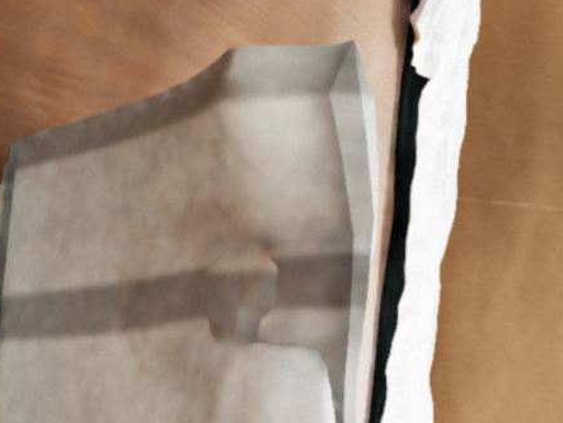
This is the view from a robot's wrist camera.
From where this photo was taken, how far away is the spot at (317, 79)? I need it in centimetres. A rough figure will do.
Answer: 11 centimetres
Could you estimate how far the spot at (108, 335) is from the camera? I need it in centimetres. A rough figure will do.
Answer: 14 centimetres
Length of the straight line joining the spot at (108, 335) and the spot at (510, 173)? I need it in centimetres. A rough figure will do.
Answer: 89 centimetres
